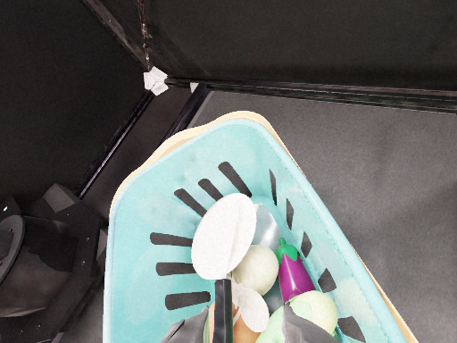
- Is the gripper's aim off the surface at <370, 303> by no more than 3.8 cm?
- no
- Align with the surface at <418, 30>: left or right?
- right
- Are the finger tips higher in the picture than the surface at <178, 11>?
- no
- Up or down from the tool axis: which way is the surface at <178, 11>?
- up
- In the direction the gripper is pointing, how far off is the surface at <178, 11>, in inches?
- approximately 11.6 in
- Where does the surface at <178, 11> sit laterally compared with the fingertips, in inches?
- left by 3.3 in
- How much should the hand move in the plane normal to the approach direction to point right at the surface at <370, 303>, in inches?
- right by 2.5 in; down by 0.7 in
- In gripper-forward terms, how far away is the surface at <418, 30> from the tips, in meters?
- approximately 0.156 m
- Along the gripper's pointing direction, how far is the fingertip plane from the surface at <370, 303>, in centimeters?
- approximately 2.5 cm
